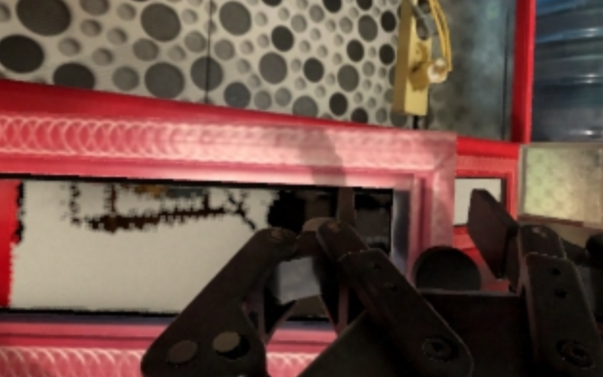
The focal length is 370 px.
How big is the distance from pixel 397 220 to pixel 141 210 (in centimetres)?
11.8

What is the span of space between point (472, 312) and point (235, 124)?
0.121 metres

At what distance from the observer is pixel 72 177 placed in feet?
0.587

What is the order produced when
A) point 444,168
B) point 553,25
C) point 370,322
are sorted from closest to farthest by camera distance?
point 370,322, point 444,168, point 553,25

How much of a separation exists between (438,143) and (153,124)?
128mm

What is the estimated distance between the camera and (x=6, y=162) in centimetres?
17.4

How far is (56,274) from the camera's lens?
18.3 cm

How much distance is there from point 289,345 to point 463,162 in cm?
37.1

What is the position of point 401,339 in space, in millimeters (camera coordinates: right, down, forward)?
(20, 29, 73)

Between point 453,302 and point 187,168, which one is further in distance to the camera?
point 187,168

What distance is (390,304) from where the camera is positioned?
0.081 m

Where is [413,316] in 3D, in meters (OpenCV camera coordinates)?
(0.023, 0.026, 0.078)

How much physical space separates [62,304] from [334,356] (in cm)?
15.8

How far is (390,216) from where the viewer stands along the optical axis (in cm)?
17.5

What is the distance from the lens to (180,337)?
0.269 feet

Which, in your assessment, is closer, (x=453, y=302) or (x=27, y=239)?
(x=453, y=302)

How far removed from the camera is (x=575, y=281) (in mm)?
86

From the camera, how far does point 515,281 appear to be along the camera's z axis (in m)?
0.122

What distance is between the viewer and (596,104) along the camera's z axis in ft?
1.695

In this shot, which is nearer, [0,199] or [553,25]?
[0,199]

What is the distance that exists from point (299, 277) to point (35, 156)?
134 mm

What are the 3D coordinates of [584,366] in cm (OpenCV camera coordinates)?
(5.0, 3.1, 6.6)

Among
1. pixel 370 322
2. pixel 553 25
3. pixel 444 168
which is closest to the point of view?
pixel 370 322
